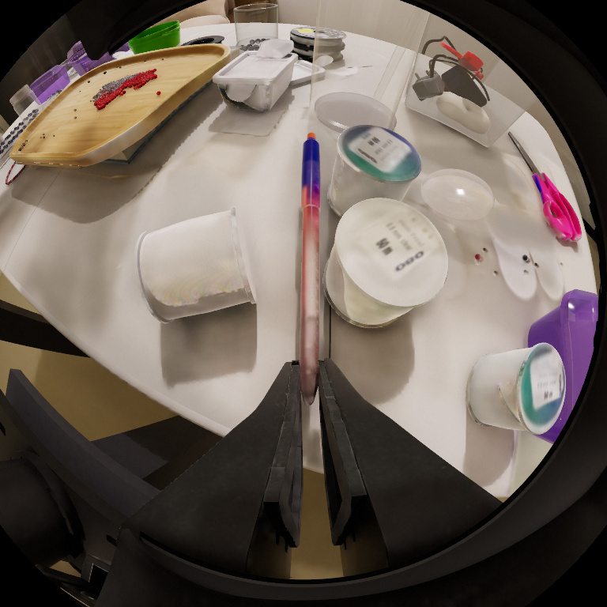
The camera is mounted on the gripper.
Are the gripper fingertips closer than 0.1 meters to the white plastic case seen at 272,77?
No.
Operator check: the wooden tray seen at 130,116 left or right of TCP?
Confirmed: left.
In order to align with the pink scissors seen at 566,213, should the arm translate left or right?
Right, no doubt.
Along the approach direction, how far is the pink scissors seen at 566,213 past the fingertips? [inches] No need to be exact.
The pink scissors seen at 566,213: 5 inches.
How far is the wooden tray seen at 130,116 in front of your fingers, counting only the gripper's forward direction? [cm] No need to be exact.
14 centimeters.
